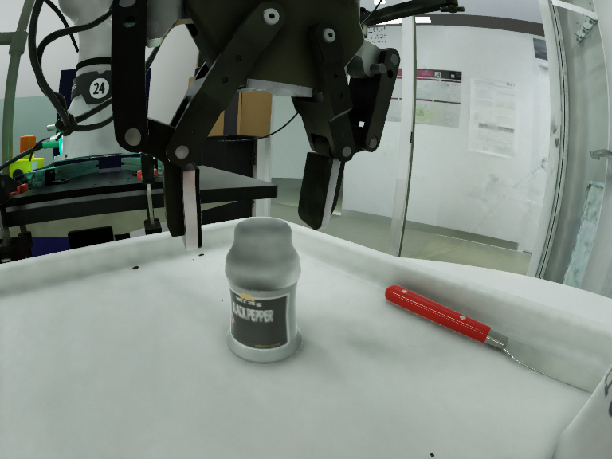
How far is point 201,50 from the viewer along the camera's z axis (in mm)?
90

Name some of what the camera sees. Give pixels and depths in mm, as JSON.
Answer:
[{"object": "small grey shaker", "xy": [264, 327], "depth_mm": 130}, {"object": "red handled knife", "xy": [547, 366], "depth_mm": 107}]

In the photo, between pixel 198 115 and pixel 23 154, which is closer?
pixel 198 115

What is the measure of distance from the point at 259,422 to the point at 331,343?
0.068 metres

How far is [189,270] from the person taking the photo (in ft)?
0.766

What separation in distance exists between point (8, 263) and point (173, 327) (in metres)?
0.181

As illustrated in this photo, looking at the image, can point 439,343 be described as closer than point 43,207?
Yes

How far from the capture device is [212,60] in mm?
88

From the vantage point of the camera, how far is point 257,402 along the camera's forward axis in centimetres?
10.6

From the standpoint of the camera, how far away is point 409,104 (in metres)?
1.508

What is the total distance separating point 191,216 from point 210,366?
0.260ft

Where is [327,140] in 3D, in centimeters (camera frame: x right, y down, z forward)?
(1.1, -4.5, 13.5)

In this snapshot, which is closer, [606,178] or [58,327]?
[58,327]

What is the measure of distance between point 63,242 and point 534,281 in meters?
2.045

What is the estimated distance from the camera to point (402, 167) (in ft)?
5.337

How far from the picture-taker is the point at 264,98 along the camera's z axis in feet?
6.090

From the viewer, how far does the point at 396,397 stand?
111 millimetres

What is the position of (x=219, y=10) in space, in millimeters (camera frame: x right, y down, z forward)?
(-31, -78, 74)
